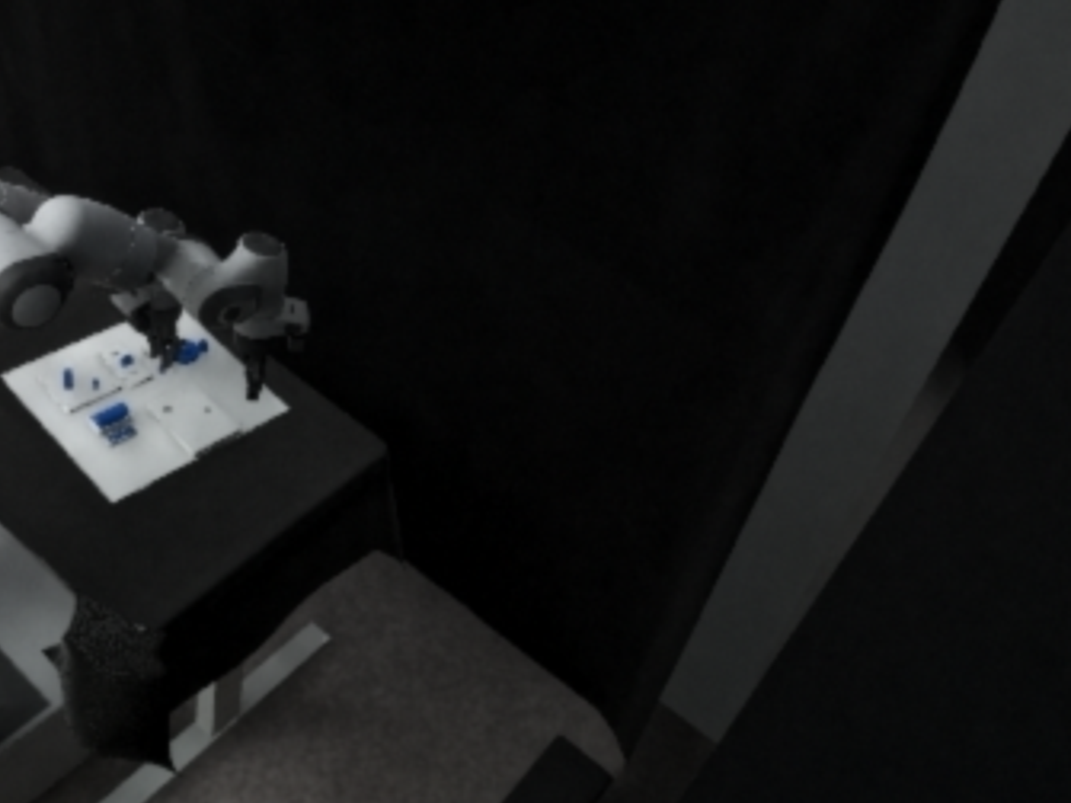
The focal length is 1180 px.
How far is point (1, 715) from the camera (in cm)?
223.8
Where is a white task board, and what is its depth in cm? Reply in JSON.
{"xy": [190, 420], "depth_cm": 219.8}
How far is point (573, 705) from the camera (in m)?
2.81
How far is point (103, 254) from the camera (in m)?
1.64
